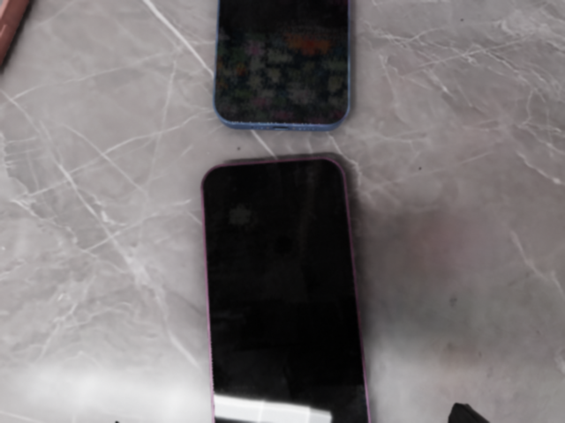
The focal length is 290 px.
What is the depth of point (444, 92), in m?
0.160
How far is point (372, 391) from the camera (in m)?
0.141
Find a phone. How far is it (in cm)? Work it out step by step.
Location: (297, 242)
Edges: (205, 296), (357, 289)
Span in the image = √((357 − 205)² + (296 − 289)²) = 152 px
True span ≈ 7.2 cm
Distance = focal length × true span / span in the image = 290 × 7.2 / 152 = 13.7 cm
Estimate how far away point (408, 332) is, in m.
0.145
